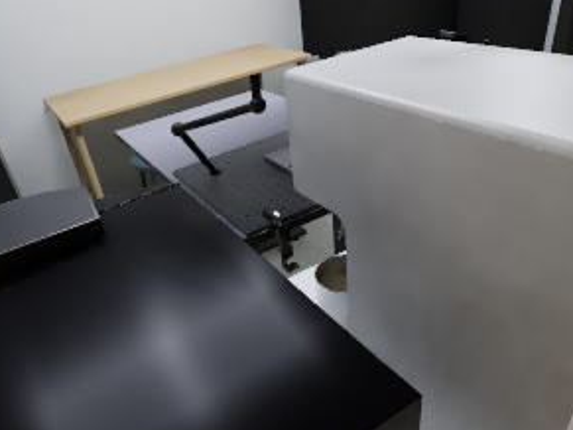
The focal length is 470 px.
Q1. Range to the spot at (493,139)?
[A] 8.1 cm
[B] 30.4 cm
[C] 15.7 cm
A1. B

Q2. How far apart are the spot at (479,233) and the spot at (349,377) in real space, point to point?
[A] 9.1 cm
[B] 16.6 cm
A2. B

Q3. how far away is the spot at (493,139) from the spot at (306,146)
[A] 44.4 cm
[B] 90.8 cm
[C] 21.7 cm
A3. C

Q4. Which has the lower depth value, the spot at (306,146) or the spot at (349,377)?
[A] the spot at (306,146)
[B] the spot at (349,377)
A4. B

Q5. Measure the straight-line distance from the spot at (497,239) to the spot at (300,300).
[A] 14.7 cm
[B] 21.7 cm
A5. A

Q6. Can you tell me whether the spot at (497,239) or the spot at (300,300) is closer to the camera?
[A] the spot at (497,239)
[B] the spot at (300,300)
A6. B

